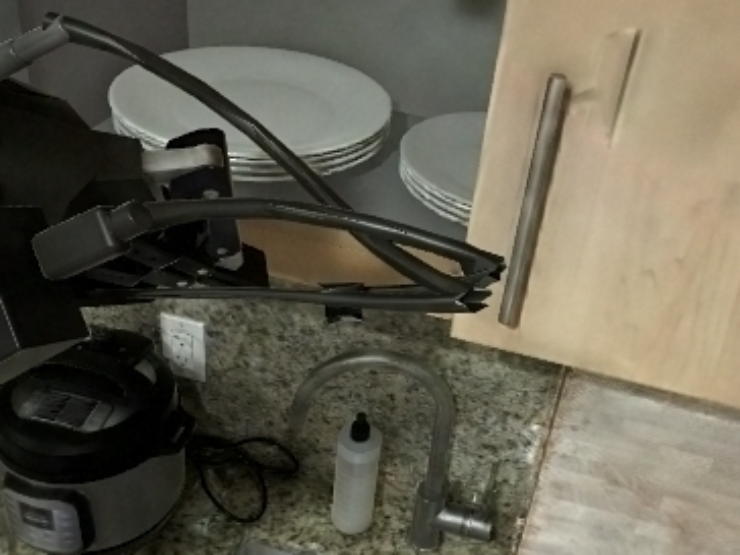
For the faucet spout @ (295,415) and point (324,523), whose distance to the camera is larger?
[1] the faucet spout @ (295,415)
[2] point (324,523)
[2]
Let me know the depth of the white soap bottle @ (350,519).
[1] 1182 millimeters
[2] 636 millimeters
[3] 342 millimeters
[1]
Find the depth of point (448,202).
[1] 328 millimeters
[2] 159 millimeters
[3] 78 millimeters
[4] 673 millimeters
[4]
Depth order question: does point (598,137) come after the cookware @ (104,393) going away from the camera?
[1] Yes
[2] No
[2]
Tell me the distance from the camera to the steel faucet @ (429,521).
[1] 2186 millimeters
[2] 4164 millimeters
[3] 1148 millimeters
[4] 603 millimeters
[3]
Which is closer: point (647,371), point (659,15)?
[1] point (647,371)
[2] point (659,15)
[2]
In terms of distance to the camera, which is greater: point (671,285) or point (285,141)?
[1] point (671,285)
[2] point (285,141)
[2]
